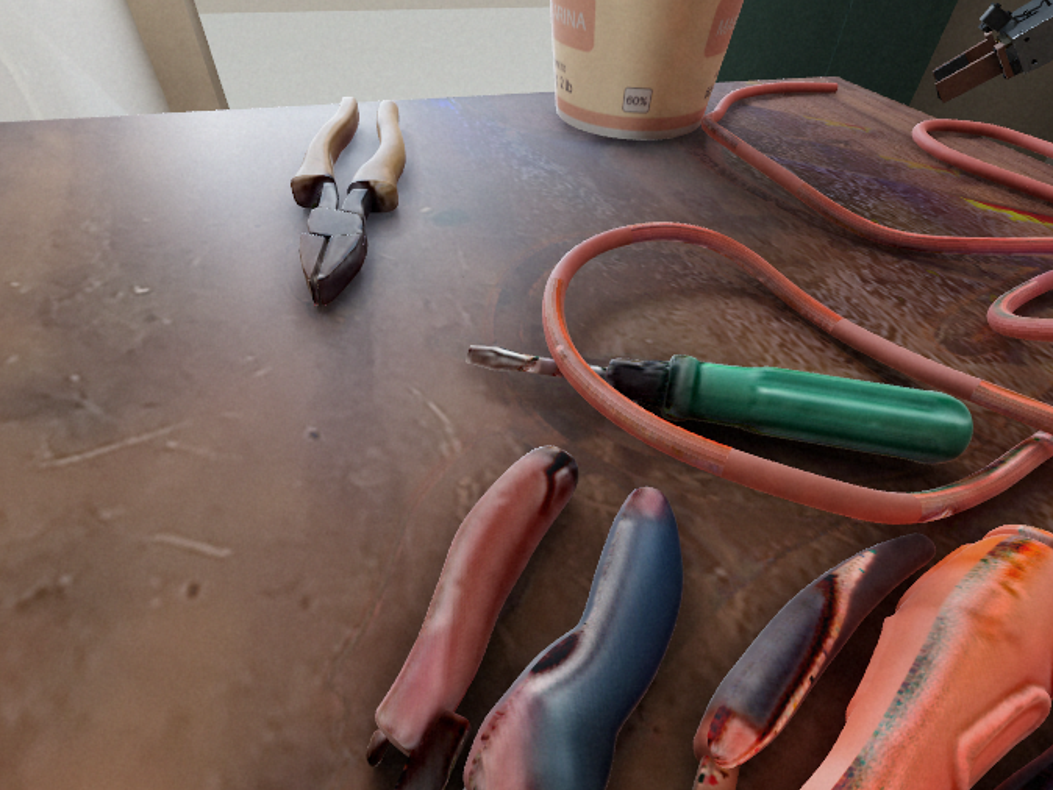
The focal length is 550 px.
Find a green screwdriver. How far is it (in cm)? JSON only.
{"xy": [838, 398], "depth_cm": 15.7}
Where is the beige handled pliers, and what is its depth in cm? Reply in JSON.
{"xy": [330, 275], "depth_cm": 20.6}
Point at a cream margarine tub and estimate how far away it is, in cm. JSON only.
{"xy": [628, 61], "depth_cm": 31.9}
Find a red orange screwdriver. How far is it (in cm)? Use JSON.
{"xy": [914, 747], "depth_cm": 9.3}
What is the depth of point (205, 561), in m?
0.137
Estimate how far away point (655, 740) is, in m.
0.112
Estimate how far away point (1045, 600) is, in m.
0.110
